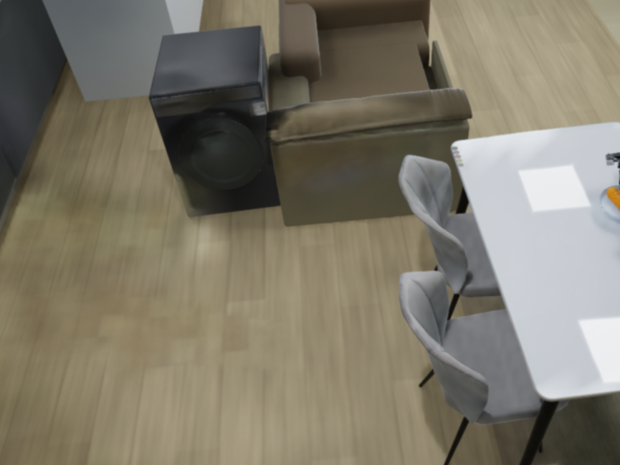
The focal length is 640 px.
<question>From the camera's point of view, is point (465, 222) more than 2 m away?</question>
<answer>yes</answer>
<question>From the camera's point of view, is the chair located at (479, 344) more than 4 m away?</question>
<answer>no</answer>
<question>From the camera's point of view, is point (411, 176) more than 1.8 m away?</question>
<answer>yes</answer>
<question>From the camera's point of view, is point (499, 393) more than 3 m away?</question>
<answer>no</answer>
<question>From the camera's point of view, is point (455, 294) more than 1 m away?</question>
<answer>yes</answer>
